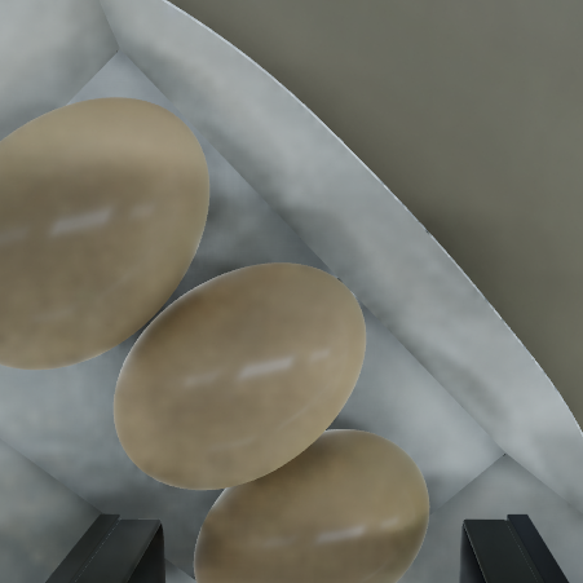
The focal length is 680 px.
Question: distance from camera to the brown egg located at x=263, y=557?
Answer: Its depth is about 5.7 inches.

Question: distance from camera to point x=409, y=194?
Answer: Its depth is about 6.4 inches.

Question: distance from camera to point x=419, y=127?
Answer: Its depth is about 6.2 inches.

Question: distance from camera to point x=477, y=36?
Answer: Its depth is about 6.0 inches.

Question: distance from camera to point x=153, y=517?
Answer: Its depth is about 7.2 inches.

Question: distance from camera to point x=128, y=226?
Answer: Its depth is about 4.7 inches.

